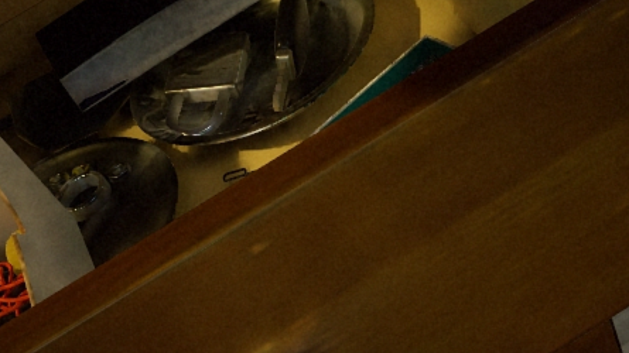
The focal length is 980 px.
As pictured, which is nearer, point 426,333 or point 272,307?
point 272,307

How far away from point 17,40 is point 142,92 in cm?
14.6

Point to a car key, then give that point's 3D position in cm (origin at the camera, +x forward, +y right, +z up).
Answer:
(289, 48), at (43.6, -1.1, 5.7)

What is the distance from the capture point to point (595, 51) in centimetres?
26.4

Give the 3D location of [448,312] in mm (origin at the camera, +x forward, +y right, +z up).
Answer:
(299, 41, -41)

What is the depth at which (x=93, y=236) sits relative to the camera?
1.451ft

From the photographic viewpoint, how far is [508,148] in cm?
27.1

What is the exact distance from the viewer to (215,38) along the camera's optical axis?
0.489 metres

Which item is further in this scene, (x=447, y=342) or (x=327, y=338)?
(x=447, y=342)

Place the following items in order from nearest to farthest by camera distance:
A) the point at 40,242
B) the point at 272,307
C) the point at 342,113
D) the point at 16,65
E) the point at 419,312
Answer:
the point at 272,307
the point at 419,312
the point at 40,242
the point at 342,113
the point at 16,65

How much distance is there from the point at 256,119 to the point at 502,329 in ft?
0.596

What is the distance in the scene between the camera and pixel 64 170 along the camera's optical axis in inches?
19.10

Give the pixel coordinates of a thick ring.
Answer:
(99, 196)

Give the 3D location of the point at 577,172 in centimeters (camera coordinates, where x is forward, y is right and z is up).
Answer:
(28.7, 7.7, 0.1)

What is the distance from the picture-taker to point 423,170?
263mm

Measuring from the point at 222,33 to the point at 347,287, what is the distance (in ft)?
0.803

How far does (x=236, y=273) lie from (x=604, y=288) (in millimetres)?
132

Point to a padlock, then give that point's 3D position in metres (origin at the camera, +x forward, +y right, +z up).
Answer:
[198,62], at (0.480, -0.057, 0.056)

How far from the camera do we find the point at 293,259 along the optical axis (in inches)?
10.36

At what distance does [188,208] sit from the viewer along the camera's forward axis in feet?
1.425
